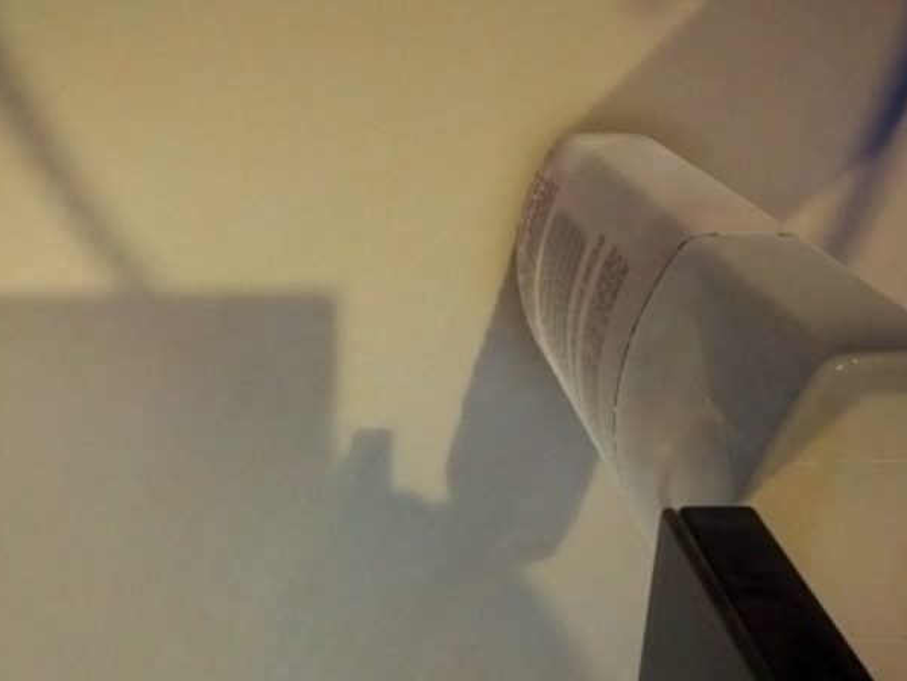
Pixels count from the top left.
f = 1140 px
Query: Looking down from my wrist, is the white container @ <599, 266> off to my left?
Result: No
Query: What's the sideways correction so the jaws line up with pixel <339, 187>?
Result: Right: 0.9 cm
Query: How much approach distance remains between the fingertips and the white container @ <599, 266>?
Result: Roughly 7.9 cm
